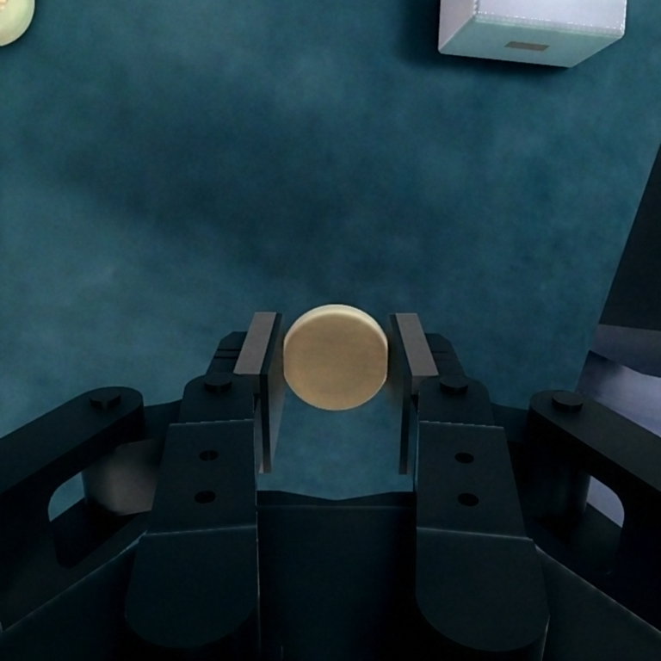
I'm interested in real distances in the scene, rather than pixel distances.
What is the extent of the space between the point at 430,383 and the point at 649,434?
0.118 ft

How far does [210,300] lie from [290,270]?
0.026 meters

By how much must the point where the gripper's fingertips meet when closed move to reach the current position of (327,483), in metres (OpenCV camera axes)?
(-0.002, 0.041, 0.052)

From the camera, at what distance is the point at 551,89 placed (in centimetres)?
20.9

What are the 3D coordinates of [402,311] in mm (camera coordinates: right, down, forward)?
(23, -6, 206)

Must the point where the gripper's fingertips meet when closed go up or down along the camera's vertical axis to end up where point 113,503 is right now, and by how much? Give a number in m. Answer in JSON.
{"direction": "down", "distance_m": 0.022}

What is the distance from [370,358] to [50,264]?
0.099m

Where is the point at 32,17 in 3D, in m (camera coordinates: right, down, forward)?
(-0.083, -0.087, 0.181)

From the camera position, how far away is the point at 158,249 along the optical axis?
192mm

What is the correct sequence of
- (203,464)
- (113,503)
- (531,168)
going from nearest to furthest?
(203,464)
(113,503)
(531,168)

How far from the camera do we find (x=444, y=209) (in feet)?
0.676

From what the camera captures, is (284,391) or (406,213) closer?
(284,391)

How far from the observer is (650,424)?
60.5 cm

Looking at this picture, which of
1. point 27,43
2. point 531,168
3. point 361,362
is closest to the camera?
point 361,362

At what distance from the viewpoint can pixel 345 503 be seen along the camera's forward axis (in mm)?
88

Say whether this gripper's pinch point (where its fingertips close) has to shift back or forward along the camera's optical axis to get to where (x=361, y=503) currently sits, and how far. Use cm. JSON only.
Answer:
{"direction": "back", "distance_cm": 6.7}

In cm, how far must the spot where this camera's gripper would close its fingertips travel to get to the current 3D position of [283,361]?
1.3

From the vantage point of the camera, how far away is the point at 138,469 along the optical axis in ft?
0.359

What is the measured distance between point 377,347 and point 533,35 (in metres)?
0.103

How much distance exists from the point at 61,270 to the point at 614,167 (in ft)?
0.583

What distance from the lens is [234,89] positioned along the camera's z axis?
0.630 feet

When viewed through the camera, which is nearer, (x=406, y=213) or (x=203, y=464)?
(x=203, y=464)

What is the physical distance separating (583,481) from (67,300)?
14.7 cm

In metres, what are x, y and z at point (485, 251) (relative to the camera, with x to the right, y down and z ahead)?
(0.050, -0.025, 0.210)

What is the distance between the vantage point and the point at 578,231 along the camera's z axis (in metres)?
0.215

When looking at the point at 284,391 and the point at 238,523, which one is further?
the point at 284,391

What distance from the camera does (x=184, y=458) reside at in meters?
0.085
